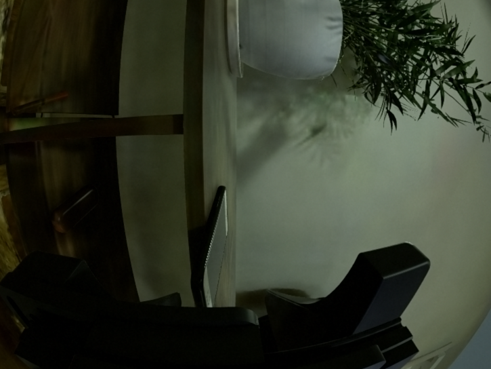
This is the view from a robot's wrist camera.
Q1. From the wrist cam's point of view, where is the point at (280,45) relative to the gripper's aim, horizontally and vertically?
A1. Right 8.2cm and up 19.6cm

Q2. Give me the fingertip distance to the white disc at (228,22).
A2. Approx. 30.6cm

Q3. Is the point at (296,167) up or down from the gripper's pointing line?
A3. Down

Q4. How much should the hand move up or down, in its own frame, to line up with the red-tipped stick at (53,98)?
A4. Up 14.3cm

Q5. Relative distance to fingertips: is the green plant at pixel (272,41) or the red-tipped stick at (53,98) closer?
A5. The green plant

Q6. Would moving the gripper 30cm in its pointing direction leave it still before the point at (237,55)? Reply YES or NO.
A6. NO

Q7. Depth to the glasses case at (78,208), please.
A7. Approx. 37.4cm

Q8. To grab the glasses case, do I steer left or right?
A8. Left

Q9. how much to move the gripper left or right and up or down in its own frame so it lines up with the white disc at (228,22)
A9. Right 1.3cm and up 22.7cm

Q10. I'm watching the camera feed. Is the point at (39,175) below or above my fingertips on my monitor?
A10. Above

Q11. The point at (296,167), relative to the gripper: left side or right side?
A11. Right

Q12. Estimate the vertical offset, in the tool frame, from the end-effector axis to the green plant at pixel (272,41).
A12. Up 20.2cm

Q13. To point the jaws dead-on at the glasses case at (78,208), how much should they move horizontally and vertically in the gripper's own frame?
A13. Left 28.0cm and down 6.8cm

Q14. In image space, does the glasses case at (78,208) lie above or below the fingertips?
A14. Above

